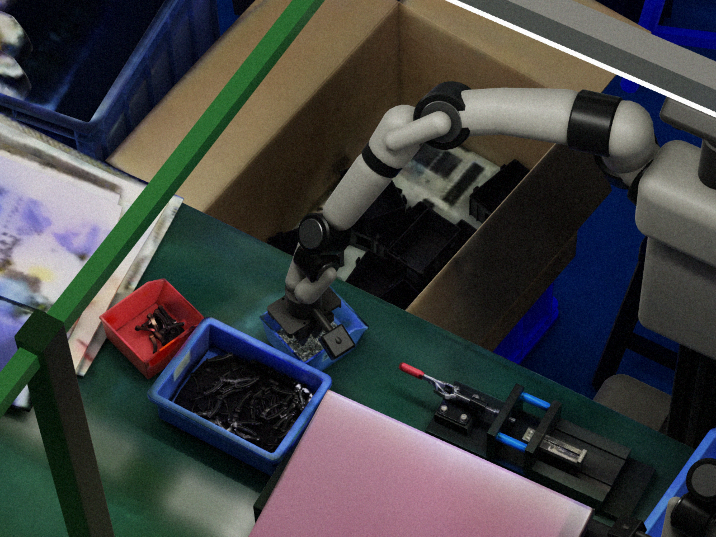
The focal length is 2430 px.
**Question:** How far away does the black housing located at x=439, y=239 sit from the point where this was shot?
**Answer:** 14.7 ft.

**Question:** Camera distance of the surface at x=346, y=280?
**Answer:** 14.5 ft.

**Question:** Depth reading at the surface at x=252, y=39?
**Answer:** 14.4 ft.

**Question:** Which one is less deep in the scene, the surface at x=474, y=220 or the surface at x=284, y=378?
**Answer:** The surface at x=284, y=378.

